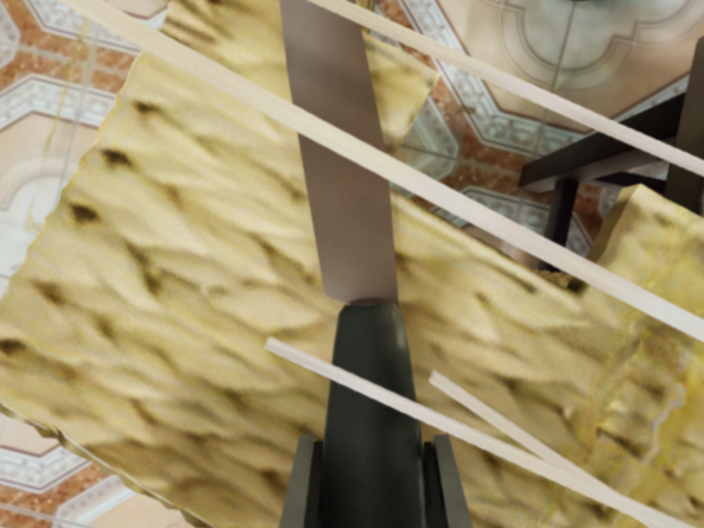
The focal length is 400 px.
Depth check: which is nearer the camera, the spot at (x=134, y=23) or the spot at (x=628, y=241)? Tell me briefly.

The spot at (x=134, y=23), by the look of it.

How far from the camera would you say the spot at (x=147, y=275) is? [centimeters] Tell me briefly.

Looks like 13.3 centimeters.

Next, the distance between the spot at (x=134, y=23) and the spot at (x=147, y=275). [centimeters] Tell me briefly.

Around 9.7 centimeters, point to point.

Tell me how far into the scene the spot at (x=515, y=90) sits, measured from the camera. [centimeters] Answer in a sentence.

Its depth is about 5.0 centimeters.

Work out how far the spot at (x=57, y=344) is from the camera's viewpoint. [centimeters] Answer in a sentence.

It's 13.4 centimeters away.

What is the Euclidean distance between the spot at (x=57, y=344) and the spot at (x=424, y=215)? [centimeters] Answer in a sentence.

I'd say 12.6 centimeters.

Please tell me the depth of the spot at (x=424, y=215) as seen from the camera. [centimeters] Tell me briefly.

Looks like 13.1 centimeters.

